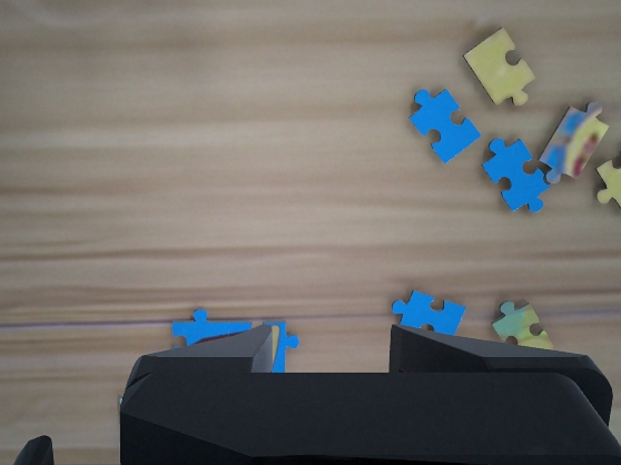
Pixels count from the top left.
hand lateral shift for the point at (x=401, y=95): Right 2.8 cm
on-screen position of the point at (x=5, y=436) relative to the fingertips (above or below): Below
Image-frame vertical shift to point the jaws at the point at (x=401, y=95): Up
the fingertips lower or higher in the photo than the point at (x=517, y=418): Higher
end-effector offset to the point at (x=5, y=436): Left 11.5 cm; down 7.5 cm; forward 7.5 cm
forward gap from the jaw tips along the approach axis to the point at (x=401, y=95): 7.9 cm
